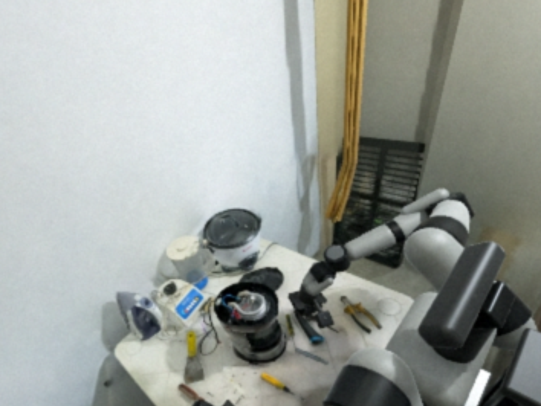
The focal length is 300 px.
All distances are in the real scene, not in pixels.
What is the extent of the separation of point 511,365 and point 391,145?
4.964 feet

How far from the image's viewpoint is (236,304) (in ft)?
2.864

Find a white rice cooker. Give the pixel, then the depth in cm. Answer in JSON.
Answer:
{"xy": [228, 257], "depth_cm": 119.5}

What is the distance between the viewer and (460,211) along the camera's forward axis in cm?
72.4

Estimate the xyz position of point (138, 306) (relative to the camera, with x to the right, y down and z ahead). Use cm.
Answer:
(-49.3, 38.7, 96.1)

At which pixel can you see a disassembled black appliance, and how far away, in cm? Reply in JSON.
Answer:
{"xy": [262, 345], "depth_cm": 90.4}

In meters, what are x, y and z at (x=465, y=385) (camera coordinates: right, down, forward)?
(0.262, 0.268, 0.449)

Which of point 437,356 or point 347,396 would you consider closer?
point 347,396

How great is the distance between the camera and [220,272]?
1263mm

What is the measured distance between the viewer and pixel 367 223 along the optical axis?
2187 mm

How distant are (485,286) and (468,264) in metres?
0.035

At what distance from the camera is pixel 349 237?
2.305 metres

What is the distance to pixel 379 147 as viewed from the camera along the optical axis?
1.870 metres

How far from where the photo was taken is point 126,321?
978 mm

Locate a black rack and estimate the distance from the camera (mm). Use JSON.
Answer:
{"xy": [353, 223], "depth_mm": 2244}

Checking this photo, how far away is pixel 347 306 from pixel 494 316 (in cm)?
74.0

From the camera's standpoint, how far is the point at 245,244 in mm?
1171

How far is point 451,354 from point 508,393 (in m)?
0.070
